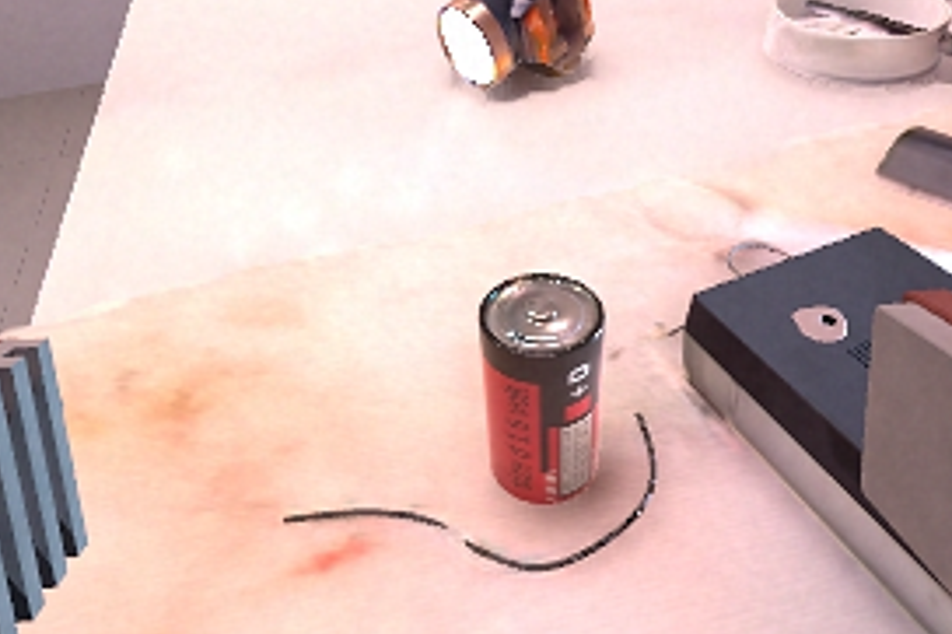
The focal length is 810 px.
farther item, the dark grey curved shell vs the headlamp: headlamp
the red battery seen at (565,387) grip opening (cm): 3
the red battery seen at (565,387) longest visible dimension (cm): 6
